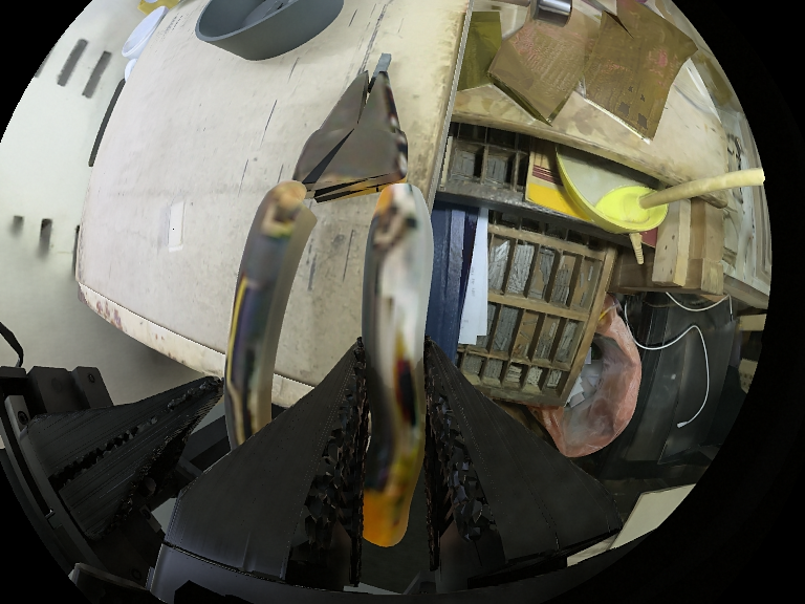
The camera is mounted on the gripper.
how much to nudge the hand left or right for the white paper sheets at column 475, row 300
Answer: 11.3 cm to the right.
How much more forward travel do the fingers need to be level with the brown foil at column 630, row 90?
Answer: 17.4 cm.
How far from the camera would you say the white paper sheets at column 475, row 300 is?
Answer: 42.7 cm.
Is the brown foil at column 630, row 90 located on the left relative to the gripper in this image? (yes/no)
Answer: No.
